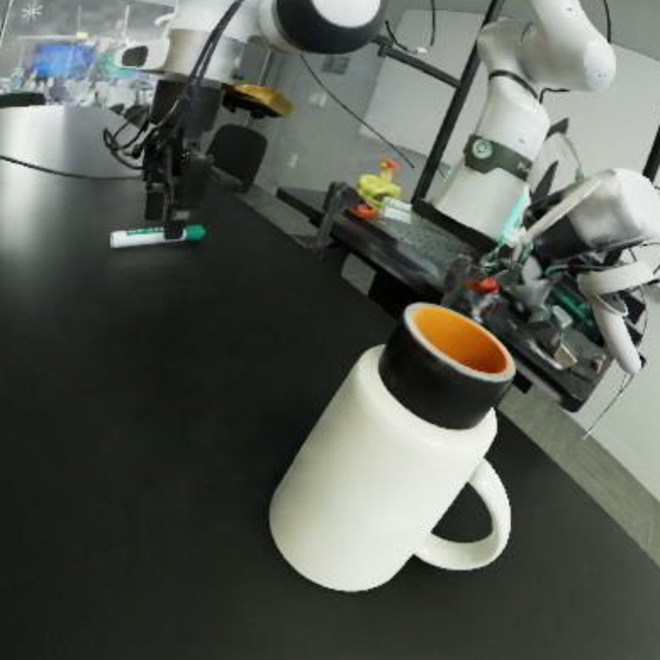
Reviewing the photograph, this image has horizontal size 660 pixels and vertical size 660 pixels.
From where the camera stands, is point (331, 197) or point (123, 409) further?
point (331, 197)

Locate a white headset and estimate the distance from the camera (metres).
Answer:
(592,216), 0.326 metres

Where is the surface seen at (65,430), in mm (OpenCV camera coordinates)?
(-154, 55, 175)

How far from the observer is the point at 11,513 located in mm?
122

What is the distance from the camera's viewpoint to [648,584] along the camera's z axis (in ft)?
0.595

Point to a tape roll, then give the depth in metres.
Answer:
[453,384], 0.110 metres

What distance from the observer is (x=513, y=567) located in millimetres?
185

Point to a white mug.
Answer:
[391, 489]

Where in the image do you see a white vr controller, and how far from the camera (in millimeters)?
(616,340), 334 millimeters

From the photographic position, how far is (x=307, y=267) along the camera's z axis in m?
0.475

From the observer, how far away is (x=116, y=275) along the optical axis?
324mm

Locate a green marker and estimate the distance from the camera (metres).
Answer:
(134, 238), 0.374 metres

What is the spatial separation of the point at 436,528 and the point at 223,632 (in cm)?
13.9

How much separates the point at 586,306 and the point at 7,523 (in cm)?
71.0

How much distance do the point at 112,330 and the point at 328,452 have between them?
21.4 cm

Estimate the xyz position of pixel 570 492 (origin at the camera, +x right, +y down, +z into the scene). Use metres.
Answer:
(0.211, 0.139, 0.260)

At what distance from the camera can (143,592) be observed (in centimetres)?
12.2

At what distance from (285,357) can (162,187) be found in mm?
277

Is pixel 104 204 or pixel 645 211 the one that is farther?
pixel 104 204

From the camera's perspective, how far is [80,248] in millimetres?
347

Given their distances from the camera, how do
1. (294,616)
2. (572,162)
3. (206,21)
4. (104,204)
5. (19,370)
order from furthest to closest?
(104,204) → (572,162) → (206,21) → (19,370) → (294,616)

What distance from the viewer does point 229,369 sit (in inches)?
10.57
